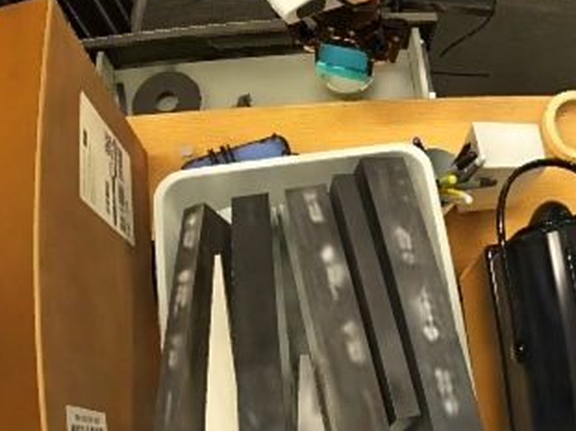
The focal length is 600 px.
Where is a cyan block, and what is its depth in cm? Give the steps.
Position in the image: (350, 61)
Endpoints: (320, 57), (368, 67)
Size in pixels = √((368 − 320)² + (67 − 57)²) = 49 px
Real size ≈ 6.1 cm
Distance from the camera = focal length × real size / size in pixels = 600 × 6.1 / 49 = 74.7 cm
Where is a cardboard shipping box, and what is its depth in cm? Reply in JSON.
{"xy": [19, 198], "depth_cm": 38.6}
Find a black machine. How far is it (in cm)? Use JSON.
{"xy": [565, 356], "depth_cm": 42.4}
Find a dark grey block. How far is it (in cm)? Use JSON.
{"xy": [336, 378], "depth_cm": 45.1}
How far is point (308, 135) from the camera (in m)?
0.739
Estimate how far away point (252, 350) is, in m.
0.467
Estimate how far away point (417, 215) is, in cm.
53.0
